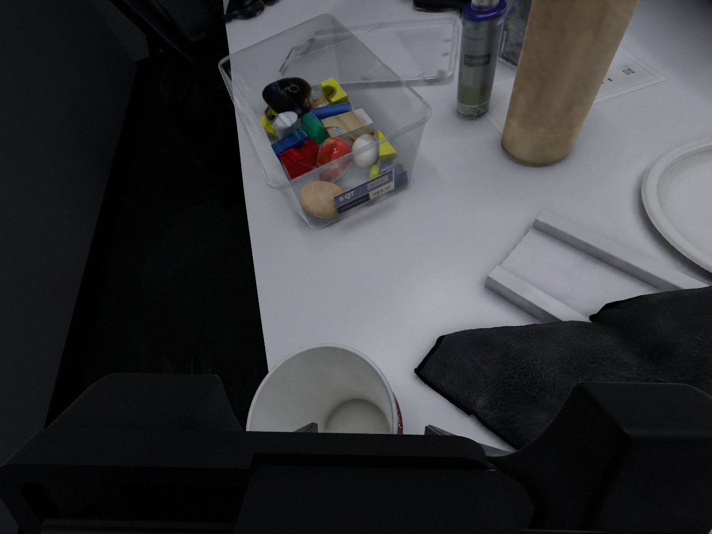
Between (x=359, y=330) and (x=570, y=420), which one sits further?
(x=359, y=330)

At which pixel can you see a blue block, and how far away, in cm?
[279, 147], 50.4 cm

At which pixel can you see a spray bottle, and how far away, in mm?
[482, 28], 399 mm

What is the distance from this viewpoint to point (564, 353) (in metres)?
0.286

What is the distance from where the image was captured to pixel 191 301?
1377 millimetres

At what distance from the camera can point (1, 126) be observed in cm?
128.1

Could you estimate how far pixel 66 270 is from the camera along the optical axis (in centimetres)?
135.9

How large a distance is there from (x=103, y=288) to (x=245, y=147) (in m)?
1.380

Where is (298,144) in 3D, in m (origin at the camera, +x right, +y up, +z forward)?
(-0.087, 0.186, 0.501)

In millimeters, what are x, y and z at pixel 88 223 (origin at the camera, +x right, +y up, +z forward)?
(-1259, 203, 1553)

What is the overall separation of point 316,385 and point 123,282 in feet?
5.354

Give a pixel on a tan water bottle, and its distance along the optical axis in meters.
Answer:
(536,126), 0.390 meters

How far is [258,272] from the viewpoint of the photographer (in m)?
0.433

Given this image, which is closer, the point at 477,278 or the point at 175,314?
the point at 477,278

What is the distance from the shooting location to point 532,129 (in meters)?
0.395

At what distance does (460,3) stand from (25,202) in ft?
5.372

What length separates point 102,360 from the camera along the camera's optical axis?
1.312 metres

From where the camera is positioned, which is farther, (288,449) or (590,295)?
(590,295)

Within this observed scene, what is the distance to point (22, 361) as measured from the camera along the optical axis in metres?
1.094

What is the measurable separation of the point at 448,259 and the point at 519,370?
144mm
